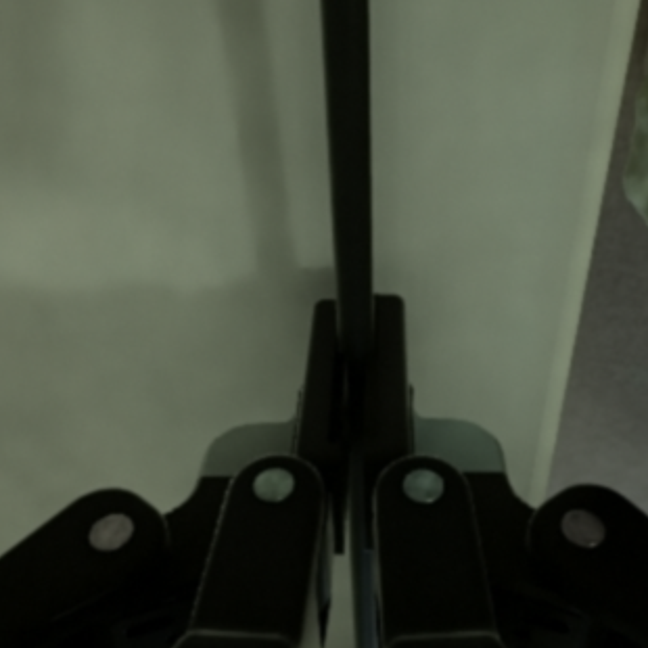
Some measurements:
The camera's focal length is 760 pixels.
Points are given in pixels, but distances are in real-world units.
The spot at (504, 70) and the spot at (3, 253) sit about 10 cm from each other.
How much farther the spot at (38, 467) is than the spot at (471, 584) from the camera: 11 cm.
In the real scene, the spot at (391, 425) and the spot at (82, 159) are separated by 7 cm, point to point.
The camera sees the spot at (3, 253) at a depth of 15 cm.
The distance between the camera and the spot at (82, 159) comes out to 13 cm.
